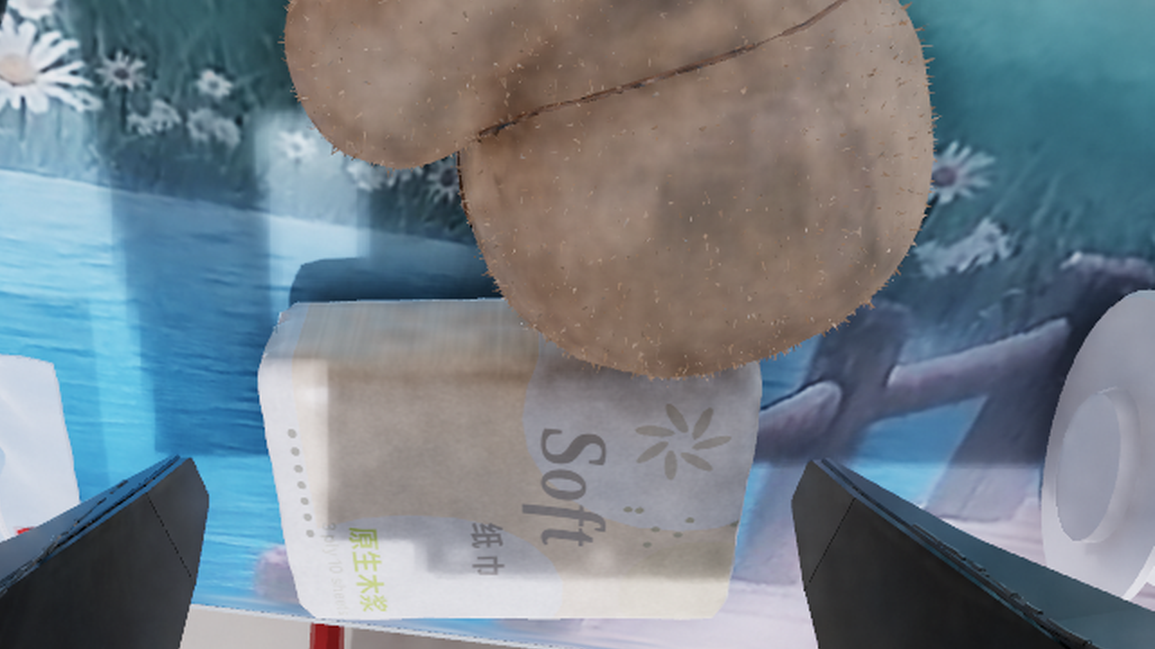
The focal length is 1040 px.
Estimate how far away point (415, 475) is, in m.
0.142
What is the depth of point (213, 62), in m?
0.129
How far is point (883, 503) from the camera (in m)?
0.122
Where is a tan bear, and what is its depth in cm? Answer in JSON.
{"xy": [763, 119], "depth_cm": 8.9}
